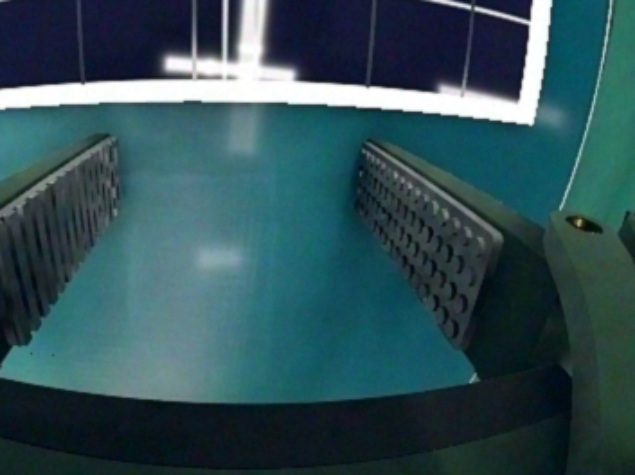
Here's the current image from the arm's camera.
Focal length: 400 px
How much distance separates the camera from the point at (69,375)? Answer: 150 mm.
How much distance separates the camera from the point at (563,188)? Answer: 144 mm.
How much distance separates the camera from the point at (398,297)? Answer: 154 mm.
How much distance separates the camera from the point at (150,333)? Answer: 142 mm.
